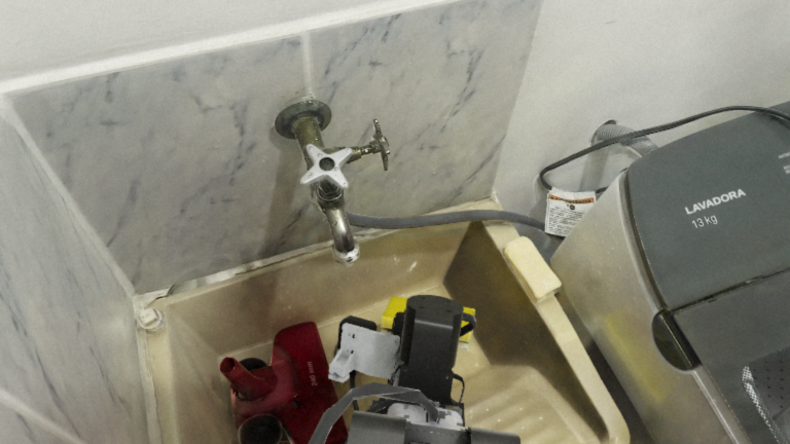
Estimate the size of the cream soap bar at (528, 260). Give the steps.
Real size ≈ 8.9 cm
Edges: (516, 238), (548, 296)
Apparent size = √((548 − 516)² + (296 − 238)²) = 66 px
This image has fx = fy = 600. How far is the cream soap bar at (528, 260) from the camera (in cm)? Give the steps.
Depth = focal length × real size ÷ apparent size = 600 × 8.9 ÷ 66 = 80.9 cm
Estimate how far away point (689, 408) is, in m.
0.649
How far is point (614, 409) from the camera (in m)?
0.721
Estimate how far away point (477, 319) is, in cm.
93.5
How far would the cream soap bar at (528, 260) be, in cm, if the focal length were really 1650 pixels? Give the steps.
Depth = focal length × real size ÷ apparent size = 1650 × 8.9 ÷ 66 = 222.5 cm
